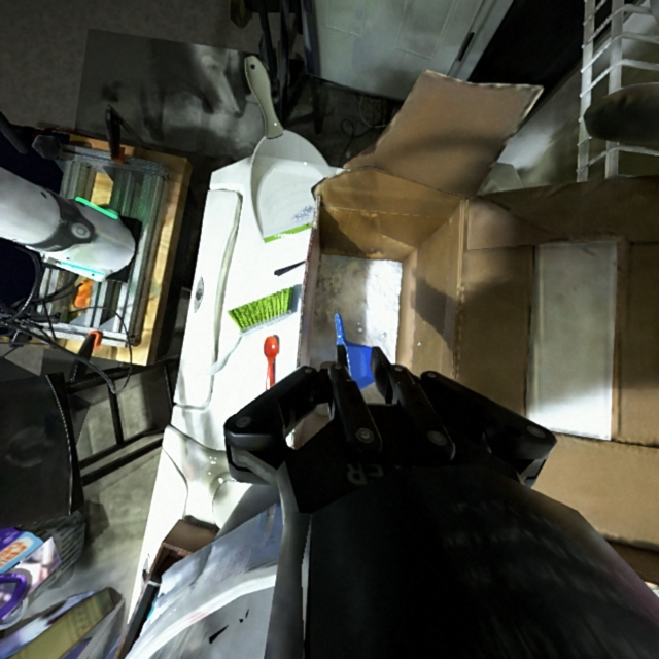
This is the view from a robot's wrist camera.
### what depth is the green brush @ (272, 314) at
It's about 432 millimetres away.

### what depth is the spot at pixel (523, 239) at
It's about 179 millimetres away.

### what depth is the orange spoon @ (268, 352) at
It's about 458 millimetres away.

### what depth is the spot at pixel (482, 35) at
It's about 944 millimetres away.

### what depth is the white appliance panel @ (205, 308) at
It's about 492 millimetres away.

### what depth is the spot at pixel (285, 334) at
It's about 464 millimetres away.

